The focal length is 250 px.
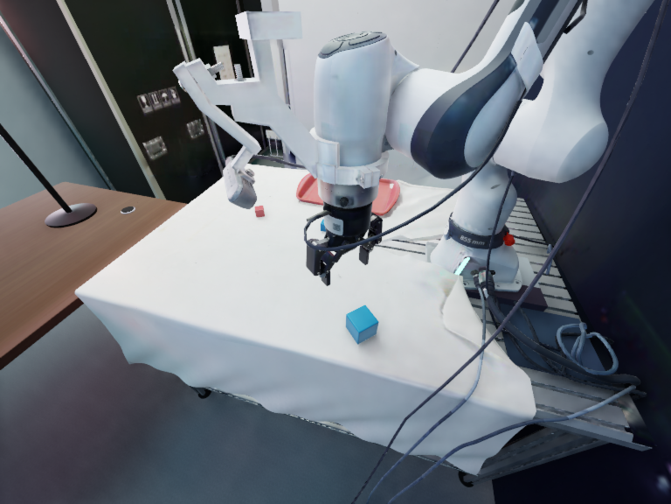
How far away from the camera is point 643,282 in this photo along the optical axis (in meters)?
0.501

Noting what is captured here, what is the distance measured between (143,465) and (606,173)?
1774 millimetres

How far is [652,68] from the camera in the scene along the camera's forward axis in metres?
0.566

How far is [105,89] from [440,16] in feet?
5.954

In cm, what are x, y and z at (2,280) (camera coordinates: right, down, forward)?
(-92.9, 7.9, 70.4)

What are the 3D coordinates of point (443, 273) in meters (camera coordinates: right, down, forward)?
(0.265, 0.053, 0.621)

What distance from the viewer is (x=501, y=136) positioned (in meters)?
0.245

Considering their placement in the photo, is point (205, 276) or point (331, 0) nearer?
point (205, 276)

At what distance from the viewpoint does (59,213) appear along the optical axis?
0.918 m

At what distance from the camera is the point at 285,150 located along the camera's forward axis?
1805 mm

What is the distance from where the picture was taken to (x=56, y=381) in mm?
1193

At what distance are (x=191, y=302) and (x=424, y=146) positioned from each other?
61.0cm

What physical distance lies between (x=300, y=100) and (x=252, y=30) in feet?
5.024

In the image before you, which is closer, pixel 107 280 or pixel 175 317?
pixel 175 317

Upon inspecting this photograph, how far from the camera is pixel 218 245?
2.526ft

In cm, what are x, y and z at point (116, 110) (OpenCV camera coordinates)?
(-131.2, -84.6, 151.4)

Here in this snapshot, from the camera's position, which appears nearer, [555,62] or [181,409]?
[555,62]

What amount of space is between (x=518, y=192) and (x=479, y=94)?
107.6 centimetres

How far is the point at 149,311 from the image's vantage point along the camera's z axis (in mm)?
597

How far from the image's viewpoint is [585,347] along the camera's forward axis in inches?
20.83

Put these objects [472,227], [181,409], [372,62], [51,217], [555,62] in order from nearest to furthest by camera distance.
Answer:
[372,62] < [555,62] < [472,227] < [51,217] < [181,409]

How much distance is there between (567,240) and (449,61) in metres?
1.022

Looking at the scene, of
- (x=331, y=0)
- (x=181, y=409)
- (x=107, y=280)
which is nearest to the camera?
(x=107, y=280)
